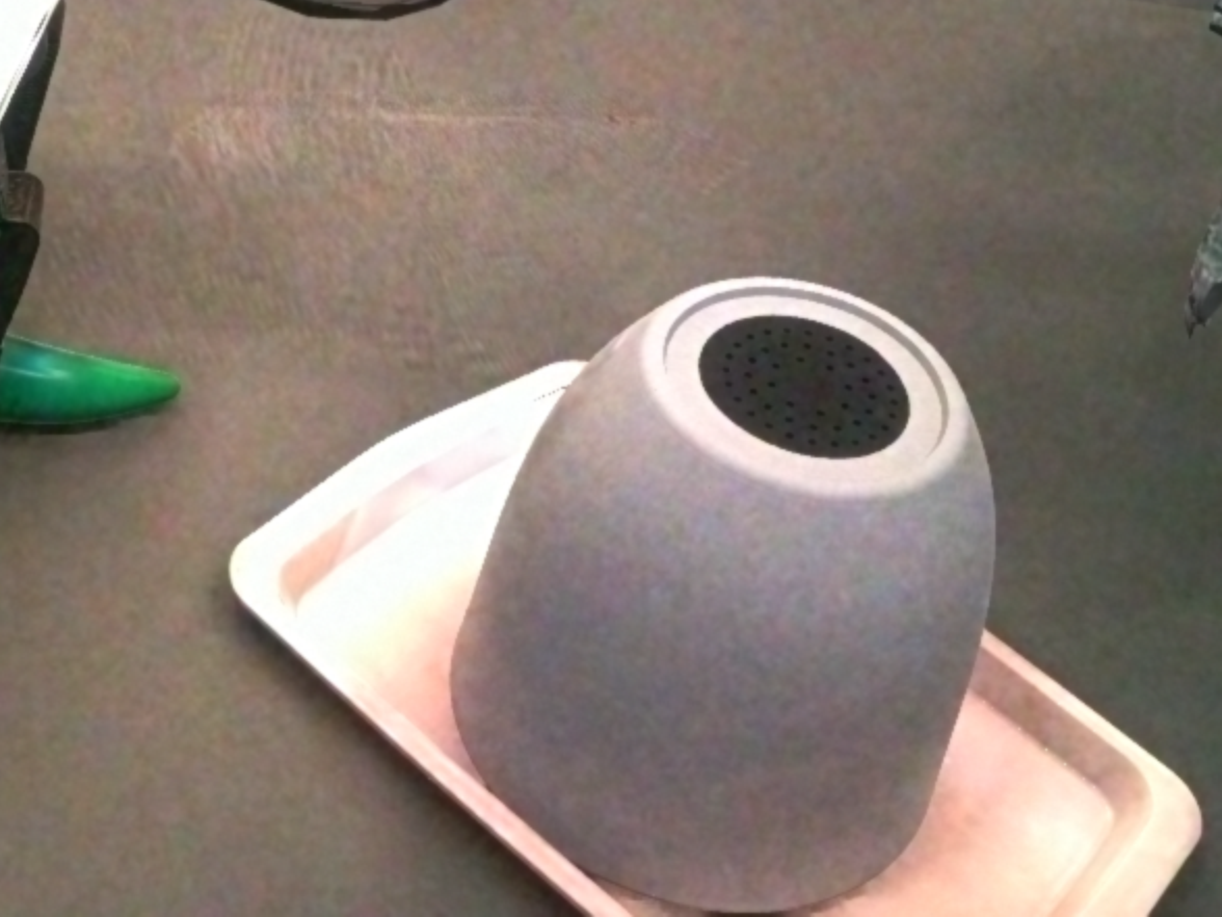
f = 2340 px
Before I do anything, I need to know how wide the gray tapered container at pixel x=738, y=693 is.
Options: 11.2 cm | 6.1 cm
11.2 cm

